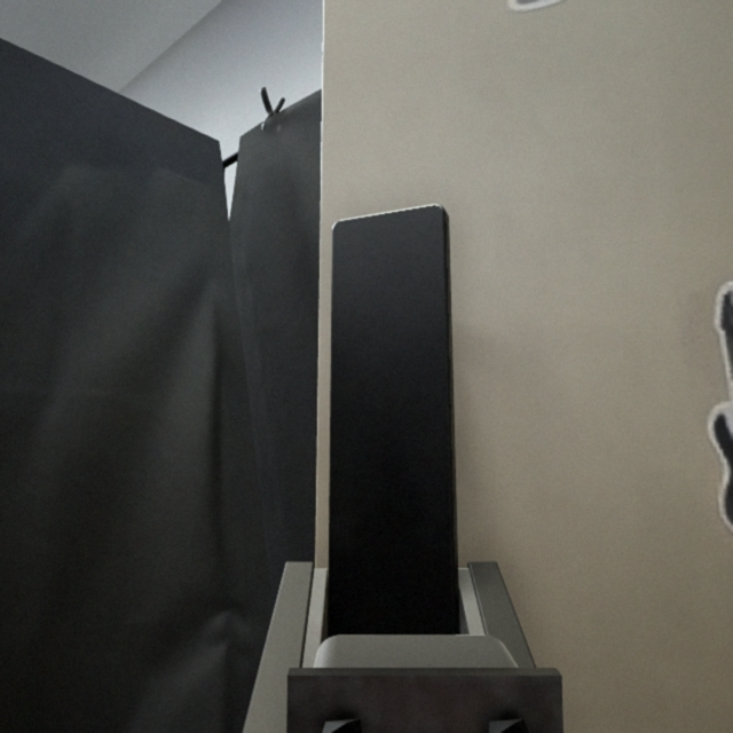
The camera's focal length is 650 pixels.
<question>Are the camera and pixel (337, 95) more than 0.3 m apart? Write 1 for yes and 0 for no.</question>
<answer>0</answer>
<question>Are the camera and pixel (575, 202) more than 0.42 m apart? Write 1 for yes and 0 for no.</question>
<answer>0</answer>
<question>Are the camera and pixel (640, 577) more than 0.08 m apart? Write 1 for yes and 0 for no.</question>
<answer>1</answer>
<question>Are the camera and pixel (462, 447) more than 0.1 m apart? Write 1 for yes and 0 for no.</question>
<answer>1</answer>
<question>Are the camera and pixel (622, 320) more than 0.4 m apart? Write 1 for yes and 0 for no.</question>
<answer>0</answer>
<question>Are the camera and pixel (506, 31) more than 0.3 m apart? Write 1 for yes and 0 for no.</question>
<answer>0</answer>
